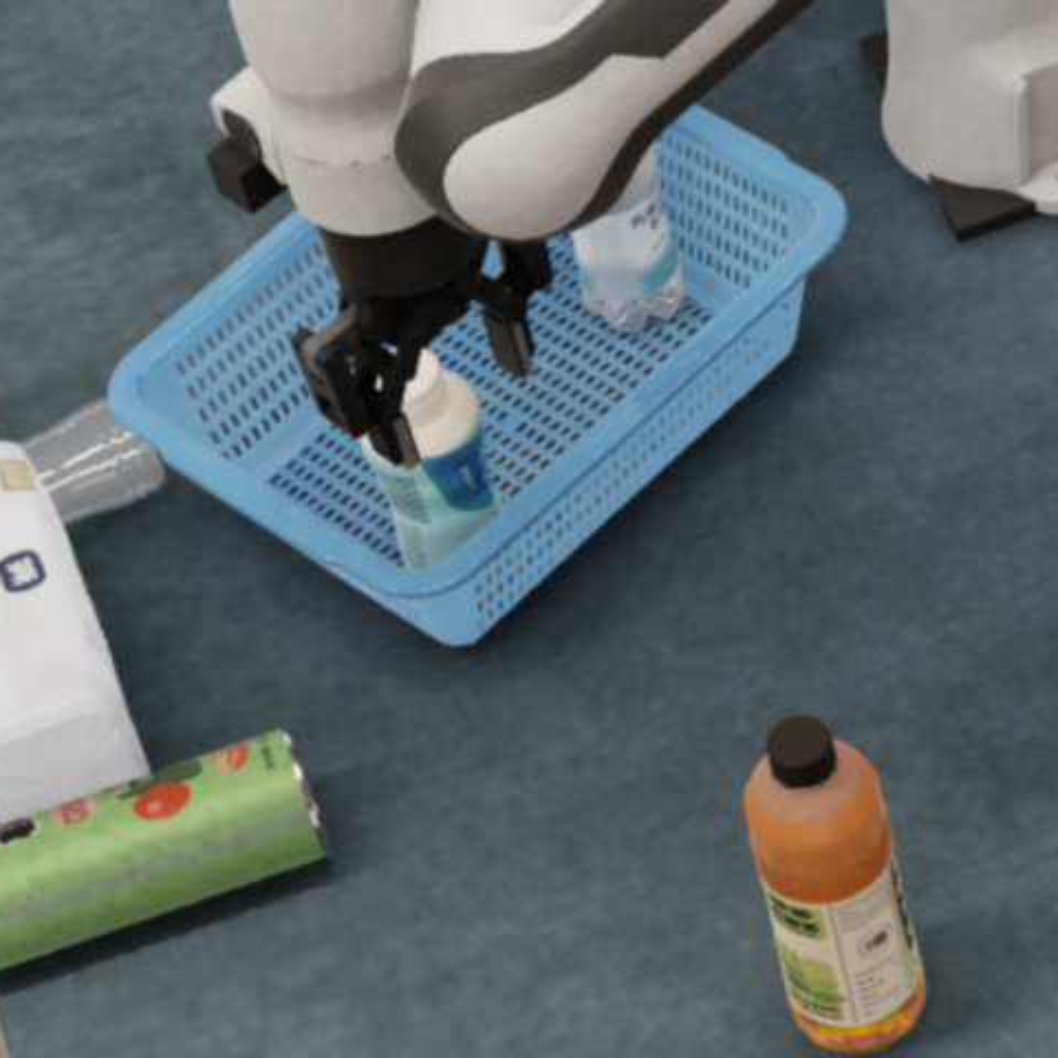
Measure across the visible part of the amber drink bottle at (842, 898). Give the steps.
Real size ≈ 6.4 cm
Opposite edges: (769, 915), (901, 885)
Apparent size = √((901 − 769)² + (915 − 885)²) = 135 px
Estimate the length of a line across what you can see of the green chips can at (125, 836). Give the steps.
Real size ≈ 7.0 cm
Opposite edges: (109, 786), (153, 916)
Apparent size = √((153 − 109)² + (916 − 786)²) = 137 px
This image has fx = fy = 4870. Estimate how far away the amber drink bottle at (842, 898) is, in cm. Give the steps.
Distance from the camera = focal length × real size ÷ apparent size = 4870 × 6.4 ÷ 135 = 230.9 cm
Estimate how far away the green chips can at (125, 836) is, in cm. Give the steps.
Distance from the camera = focal length × real size ÷ apparent size = 4870 × 7.0 ÷ 137 = 248.8 cm
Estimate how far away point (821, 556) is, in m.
2.587
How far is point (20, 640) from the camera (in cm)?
249.0
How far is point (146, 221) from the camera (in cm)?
283.6
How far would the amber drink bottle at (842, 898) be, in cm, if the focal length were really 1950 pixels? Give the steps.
Distance from the camera = focal length × real size ÷ apparent size = 1950 × 6.4 ÷ 135 = 92.4 cm
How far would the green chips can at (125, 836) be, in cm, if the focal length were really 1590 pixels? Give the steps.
Distance from the camera = focal length × real size ÷ apparent size = 1590 × 7.0 ÷ 137 = 81.2 cm
